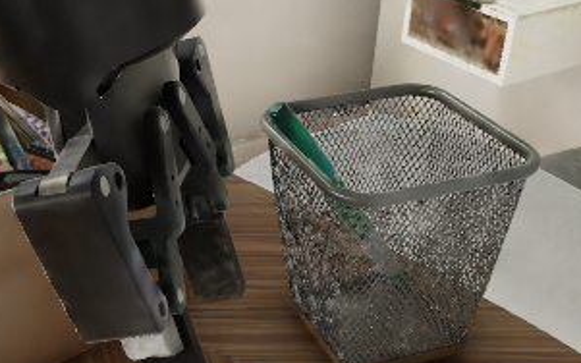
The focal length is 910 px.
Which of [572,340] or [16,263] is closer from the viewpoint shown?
[16,263]

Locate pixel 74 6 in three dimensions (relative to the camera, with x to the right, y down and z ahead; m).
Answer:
(-0.063, -0.051, 0.263)

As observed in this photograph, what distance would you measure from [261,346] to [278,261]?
0.259 feet

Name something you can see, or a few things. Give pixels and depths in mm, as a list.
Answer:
- mesh pen holder (439, 344): 451 mm

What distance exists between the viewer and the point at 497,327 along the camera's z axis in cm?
48.3

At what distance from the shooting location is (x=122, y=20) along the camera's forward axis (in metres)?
0.267

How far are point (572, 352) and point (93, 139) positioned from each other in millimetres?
293

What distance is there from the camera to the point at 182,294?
0.986 ft

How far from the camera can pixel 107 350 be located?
44.8 cm

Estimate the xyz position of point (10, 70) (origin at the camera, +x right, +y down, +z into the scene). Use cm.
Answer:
(-8.7, -3.5, 27.6)

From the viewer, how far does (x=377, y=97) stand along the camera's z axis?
46.7 cm

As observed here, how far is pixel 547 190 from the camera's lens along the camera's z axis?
41.13 inches

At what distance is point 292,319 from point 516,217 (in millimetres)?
561

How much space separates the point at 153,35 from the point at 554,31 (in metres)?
1.887

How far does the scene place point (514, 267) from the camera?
36.38 inches

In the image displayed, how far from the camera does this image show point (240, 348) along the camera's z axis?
1.494 feet
